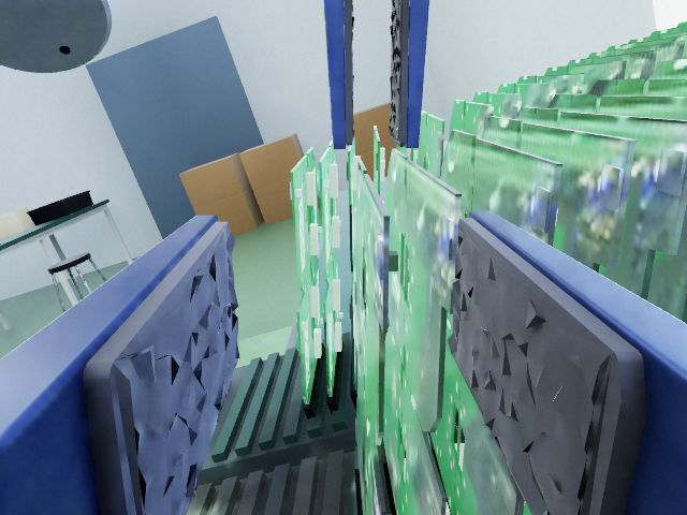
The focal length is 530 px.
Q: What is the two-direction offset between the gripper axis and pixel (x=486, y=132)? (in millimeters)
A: right: 64 / up: 19
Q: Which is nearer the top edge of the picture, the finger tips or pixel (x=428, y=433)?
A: the finger tips
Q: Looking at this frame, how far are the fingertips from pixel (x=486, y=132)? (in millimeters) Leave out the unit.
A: 152
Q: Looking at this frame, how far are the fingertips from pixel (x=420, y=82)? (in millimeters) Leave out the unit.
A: 92
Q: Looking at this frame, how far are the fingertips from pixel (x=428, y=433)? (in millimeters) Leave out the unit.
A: 235
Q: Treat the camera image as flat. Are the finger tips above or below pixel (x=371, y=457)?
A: above
